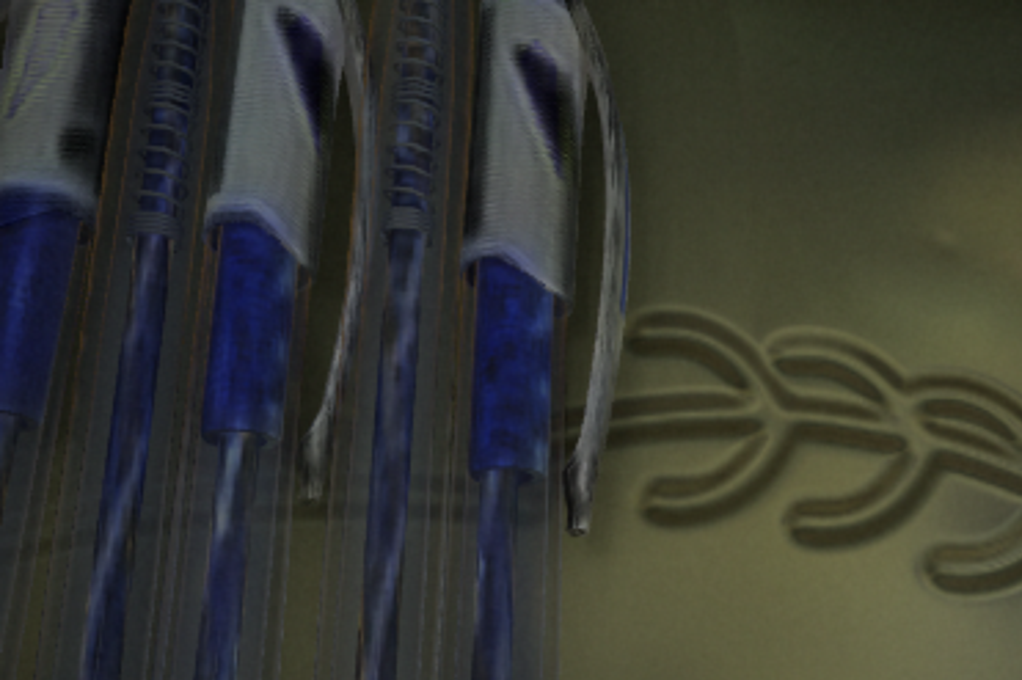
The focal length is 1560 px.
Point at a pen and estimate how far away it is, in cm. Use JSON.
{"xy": [499, 298], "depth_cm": 12.8}
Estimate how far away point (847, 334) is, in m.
0.137
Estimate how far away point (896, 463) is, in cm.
13.3
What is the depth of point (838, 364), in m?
0.137
